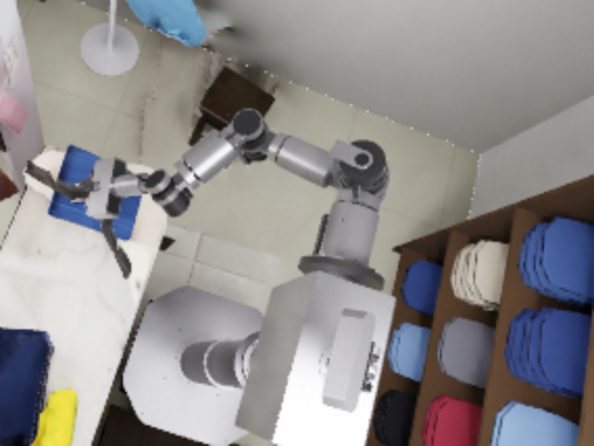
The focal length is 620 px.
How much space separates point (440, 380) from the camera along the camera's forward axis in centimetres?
264.9

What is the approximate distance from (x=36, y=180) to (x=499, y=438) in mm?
1649

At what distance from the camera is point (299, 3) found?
269.5 centimetres

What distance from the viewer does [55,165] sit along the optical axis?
5.301ft

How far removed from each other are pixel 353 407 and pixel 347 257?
358mm

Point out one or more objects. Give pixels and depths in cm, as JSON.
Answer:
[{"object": "dark blue folded jeans", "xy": [7, 401], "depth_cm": 125.3}]

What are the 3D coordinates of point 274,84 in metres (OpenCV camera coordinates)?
(-0.139, -0.748, 3.310)

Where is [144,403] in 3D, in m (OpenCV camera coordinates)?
(-0.609, 0.709, 2.396)

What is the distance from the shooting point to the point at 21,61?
1.843 m

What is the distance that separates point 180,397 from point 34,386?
1.186m

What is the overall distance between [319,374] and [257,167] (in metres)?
2.131

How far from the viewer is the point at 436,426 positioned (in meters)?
2.483

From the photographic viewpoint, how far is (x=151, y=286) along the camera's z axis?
113.03 inches

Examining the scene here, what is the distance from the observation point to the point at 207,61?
10.538 feet

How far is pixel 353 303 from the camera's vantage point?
1.186m
